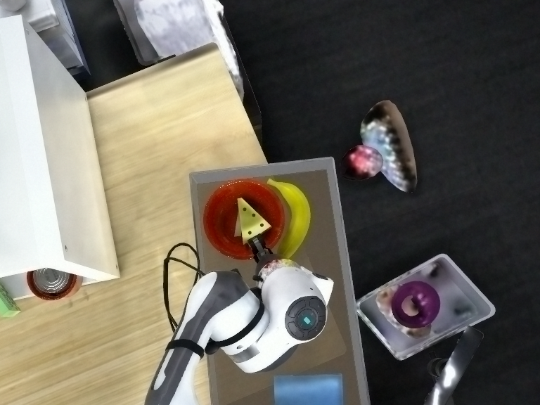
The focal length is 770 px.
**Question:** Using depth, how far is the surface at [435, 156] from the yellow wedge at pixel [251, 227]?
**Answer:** 1.28 m

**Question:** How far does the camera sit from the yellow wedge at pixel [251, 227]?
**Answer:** 1.53 m

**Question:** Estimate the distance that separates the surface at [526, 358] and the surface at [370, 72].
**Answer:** 1.11 m

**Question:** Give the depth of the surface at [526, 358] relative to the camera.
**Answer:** 2.53 m

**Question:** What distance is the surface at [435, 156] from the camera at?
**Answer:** 2.64 m

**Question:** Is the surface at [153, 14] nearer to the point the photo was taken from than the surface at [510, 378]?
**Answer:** Yes

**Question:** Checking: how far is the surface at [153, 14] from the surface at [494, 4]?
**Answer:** 1.30 m

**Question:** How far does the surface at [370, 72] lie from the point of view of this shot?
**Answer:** 2.69 m

